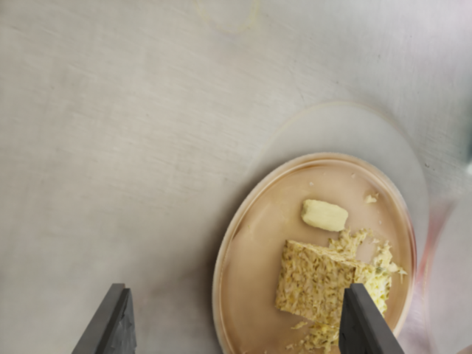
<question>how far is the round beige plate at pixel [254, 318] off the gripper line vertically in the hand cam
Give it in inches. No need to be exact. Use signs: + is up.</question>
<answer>-8</answer>
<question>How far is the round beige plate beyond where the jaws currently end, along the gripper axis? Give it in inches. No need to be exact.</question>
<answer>10</answer>
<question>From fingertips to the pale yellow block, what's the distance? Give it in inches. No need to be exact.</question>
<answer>14</answer>
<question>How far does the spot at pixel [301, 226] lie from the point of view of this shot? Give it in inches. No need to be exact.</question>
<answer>18</answer>
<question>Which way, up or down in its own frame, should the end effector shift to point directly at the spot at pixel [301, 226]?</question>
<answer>down</answer>
